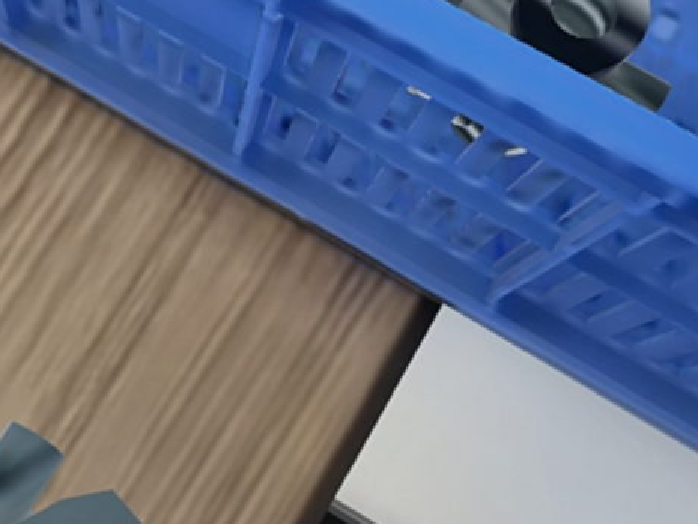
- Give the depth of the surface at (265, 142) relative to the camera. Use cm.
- ~33 centimeters
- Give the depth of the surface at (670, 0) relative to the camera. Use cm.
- ~40 centimeters
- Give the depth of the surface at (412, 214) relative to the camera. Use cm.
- ~32 centimeters
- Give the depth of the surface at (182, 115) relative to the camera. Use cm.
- ~33 centimeters
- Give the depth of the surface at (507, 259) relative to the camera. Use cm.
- ~32 centimeters
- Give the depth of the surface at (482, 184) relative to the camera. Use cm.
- ~28 centimeters
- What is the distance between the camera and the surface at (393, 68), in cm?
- ~24 centimeters
